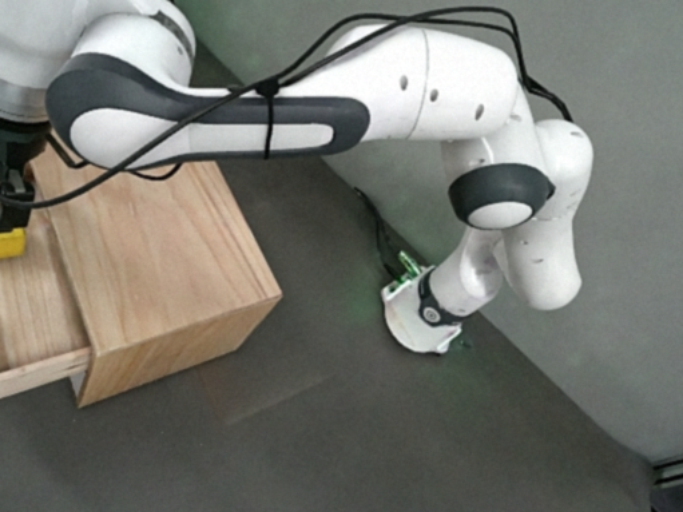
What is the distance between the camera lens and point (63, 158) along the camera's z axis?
48.3cm

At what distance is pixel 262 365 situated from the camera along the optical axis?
913 millimetres

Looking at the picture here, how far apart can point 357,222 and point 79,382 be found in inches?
27.46

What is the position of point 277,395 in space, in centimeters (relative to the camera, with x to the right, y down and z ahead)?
(-11.1, 23.7, 89.8)

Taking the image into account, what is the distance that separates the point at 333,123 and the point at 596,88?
677mm

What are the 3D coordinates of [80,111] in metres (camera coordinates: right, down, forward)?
(-0.190, -0.106, 0.364)

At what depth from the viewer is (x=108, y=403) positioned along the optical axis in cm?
76.5

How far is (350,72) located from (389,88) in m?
0.039

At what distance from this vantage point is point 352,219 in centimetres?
121.9

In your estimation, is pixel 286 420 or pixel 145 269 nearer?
pixel 145 269

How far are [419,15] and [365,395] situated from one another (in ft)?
2.335

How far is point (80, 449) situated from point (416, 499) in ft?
1.812

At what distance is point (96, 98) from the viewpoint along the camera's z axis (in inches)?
14.22

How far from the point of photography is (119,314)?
0.630 meters

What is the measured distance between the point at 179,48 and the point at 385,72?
0.596ft

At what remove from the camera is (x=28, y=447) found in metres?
0.692

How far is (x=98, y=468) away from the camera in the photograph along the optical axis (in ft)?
2.355

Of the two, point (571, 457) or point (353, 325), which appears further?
point (571, 457)

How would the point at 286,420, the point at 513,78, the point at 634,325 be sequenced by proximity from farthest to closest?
the point at 634,325
the point at 286,420
the point at 513,78

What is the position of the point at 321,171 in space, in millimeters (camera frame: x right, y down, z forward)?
(-50, -212, 1257)

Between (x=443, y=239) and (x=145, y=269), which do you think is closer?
(x=145, y=269)

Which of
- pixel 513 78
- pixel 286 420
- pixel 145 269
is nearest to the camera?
pixel 513 78

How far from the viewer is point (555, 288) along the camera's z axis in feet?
2.620
